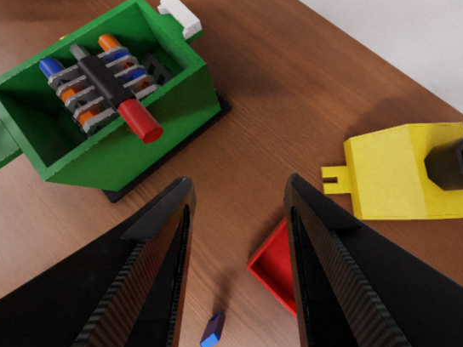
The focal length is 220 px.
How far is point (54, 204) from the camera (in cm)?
28.4
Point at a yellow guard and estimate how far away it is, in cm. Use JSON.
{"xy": [455, 163], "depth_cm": 20.6}
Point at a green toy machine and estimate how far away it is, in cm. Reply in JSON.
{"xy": [129, 129], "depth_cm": 20.4}
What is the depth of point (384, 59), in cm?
36.0
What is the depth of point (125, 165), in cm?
24.8
